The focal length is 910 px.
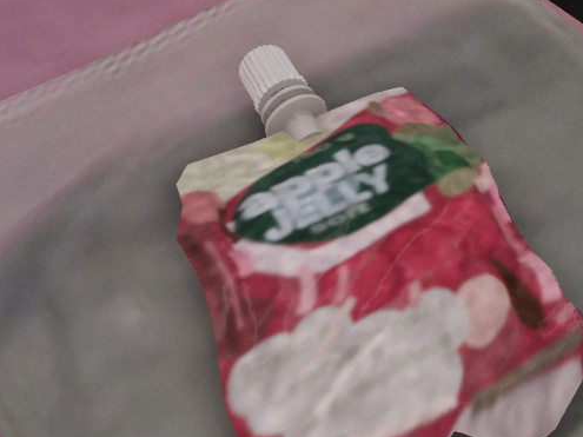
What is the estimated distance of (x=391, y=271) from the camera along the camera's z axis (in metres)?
0.228

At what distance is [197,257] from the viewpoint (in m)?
0.239

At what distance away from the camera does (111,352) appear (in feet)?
0.817

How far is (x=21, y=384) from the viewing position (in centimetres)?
25.1

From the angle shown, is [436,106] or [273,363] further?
[436,106]

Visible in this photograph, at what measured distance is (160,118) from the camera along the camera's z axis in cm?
30.4

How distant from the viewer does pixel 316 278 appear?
0.752 ft

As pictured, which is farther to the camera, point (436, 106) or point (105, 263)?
point (436, 106)

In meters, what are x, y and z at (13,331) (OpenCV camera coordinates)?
(-0.077, 0.031, 0.256)

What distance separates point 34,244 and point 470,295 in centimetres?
12.9

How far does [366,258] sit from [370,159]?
0.033 meters

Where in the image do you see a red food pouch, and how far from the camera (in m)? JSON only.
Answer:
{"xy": [411, 237], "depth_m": 0.233}

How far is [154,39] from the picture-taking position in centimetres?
32.8

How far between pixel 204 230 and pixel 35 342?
0.186 ft

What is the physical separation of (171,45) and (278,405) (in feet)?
0.508

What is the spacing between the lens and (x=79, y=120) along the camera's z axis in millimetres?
308

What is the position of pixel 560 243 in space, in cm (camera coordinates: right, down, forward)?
(7.8, 0.7, 26.1)

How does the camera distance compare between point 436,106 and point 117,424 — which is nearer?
point 117,424
